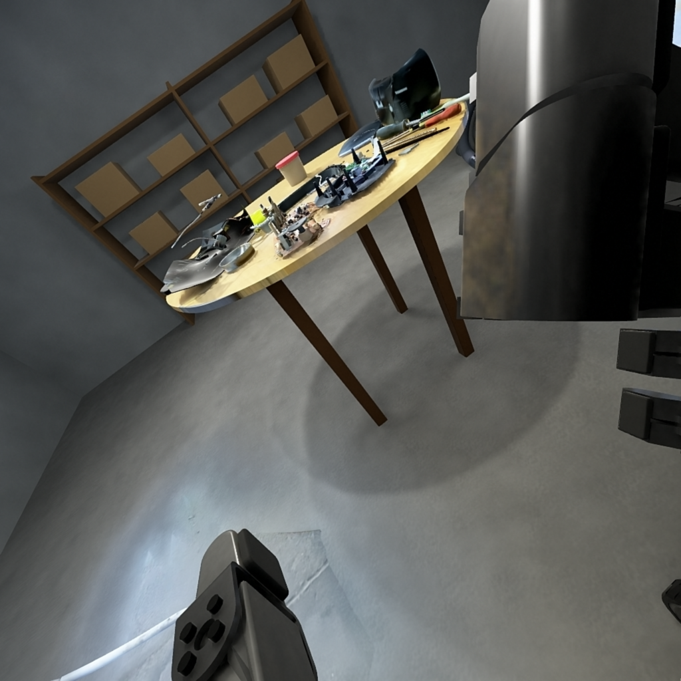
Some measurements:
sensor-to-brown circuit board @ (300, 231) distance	0.596 m.
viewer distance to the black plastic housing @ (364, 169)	0.678 m.
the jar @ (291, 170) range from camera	1.061 m.
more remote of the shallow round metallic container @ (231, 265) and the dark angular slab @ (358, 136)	The dark angular slab.
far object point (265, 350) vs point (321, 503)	Point (265, 350).
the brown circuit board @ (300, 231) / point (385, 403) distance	0.854 m.
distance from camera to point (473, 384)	1.123 m.
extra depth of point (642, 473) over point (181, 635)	0.660 m.
